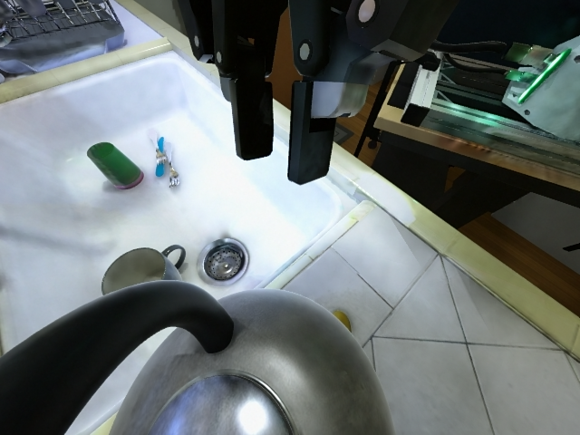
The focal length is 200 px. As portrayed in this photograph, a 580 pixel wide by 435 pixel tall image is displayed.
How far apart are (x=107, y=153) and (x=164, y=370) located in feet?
1.823

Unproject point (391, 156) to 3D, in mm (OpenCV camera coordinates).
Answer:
(668, -401, 1326)

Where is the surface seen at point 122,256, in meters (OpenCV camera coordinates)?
(-0.295, 0.070, 0.358)

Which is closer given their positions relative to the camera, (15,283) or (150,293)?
(150,293)

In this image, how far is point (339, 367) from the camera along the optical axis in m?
0.115

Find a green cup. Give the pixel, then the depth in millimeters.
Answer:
(111, 161), 480 millimeters

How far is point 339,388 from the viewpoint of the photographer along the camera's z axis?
0.106 m

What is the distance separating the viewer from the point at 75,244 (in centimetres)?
42.1

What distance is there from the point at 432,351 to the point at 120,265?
48.7 centimetres

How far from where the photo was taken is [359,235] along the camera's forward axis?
0.976 ft

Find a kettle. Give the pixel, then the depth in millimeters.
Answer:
(62, 366), 40 millimeters

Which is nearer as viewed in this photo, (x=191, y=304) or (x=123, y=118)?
(x=191, y=304)

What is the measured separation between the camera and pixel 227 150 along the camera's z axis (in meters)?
0.606

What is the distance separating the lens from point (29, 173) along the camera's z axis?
1.524ft

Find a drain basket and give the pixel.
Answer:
[224, 268]

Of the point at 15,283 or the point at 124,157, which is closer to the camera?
the point at 15,283

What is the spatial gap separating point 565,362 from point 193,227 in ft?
2.032

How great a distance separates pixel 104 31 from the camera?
1.943ft

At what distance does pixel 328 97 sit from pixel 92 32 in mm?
931

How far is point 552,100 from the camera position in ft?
1.084

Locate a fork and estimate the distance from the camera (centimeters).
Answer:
[172,176], 56.7 centimeters
